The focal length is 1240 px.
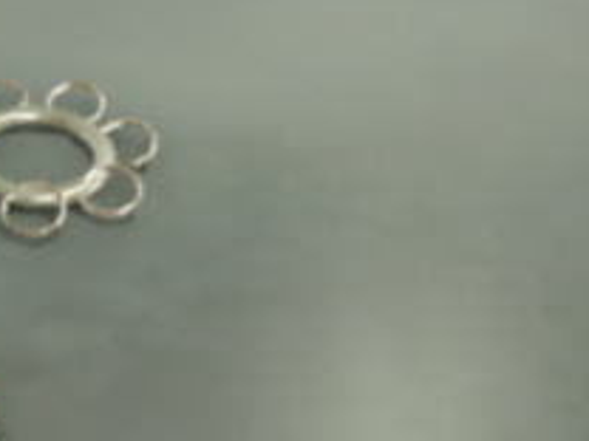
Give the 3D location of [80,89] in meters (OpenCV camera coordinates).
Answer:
(-0.048, -0.030, 0.278)

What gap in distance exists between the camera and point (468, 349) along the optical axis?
235 millimetres

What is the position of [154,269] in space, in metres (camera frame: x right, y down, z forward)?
(-0.027, 0.009, 0.236)

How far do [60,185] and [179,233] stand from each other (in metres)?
0.03

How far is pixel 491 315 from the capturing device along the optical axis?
244mm

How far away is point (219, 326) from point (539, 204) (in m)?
0.08

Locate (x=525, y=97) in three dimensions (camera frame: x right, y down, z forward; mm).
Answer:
(55, -30, 307)

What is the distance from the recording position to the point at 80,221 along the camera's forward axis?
243mm

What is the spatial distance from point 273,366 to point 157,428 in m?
0.03

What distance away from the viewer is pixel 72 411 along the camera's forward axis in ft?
0.67

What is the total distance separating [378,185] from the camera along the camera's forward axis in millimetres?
270

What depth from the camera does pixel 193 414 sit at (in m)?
0.21

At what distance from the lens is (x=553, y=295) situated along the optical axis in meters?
0.25

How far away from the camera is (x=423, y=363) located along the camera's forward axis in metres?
0.23

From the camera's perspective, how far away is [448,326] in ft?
0.79
